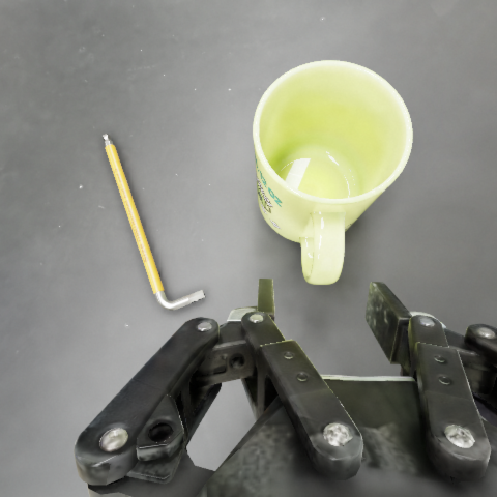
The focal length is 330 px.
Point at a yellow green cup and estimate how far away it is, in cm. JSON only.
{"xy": [360, 135], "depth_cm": 23.1}
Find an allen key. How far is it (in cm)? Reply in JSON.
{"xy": [148, 259], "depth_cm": 25.2}
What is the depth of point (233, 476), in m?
0.07
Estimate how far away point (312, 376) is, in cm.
8.7
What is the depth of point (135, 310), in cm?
25.2
